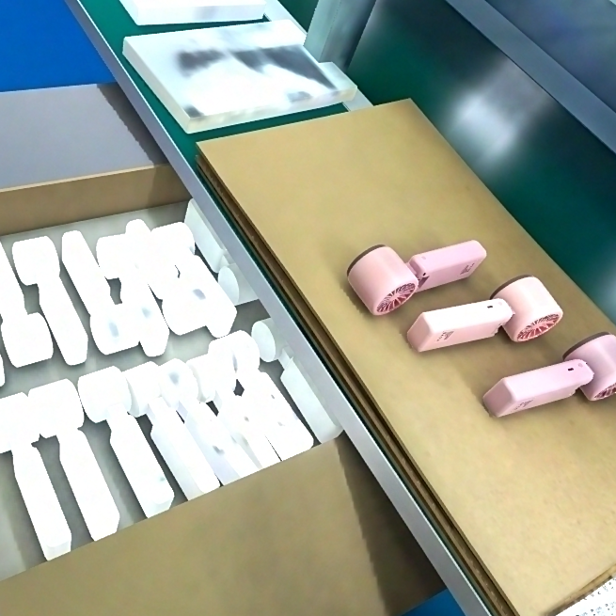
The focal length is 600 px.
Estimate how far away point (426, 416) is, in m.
0.619
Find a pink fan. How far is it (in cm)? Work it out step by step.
Location: (524, 319)
Edges: (414, 349), (551, 297)
Apparent size = sqrt((551 - 414)^2 + (349 - 297)^2) = 147 px
Actual size: about 16.8 cm
Depth = focal length * actual size / apparent size = 600 * 16.8 / 147 = 68.6 cm
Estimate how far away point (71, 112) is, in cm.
91.3
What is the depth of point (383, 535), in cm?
67.9
